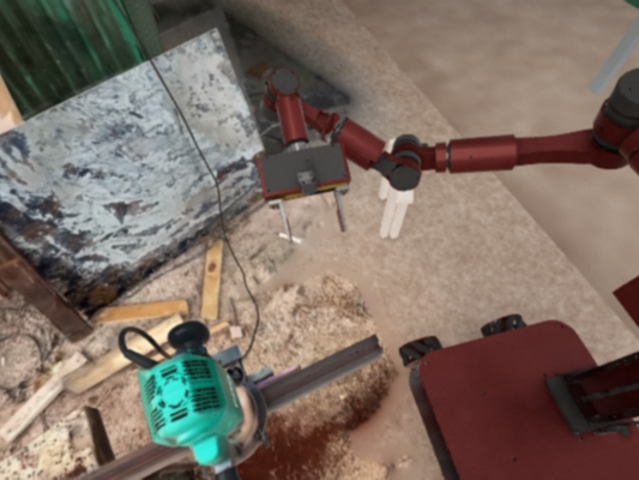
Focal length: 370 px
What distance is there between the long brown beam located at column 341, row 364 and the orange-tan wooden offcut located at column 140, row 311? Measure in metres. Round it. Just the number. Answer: 1.4
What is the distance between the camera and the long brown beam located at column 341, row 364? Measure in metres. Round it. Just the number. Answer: 0.7
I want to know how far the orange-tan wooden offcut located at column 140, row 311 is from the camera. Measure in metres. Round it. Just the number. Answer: 1.7
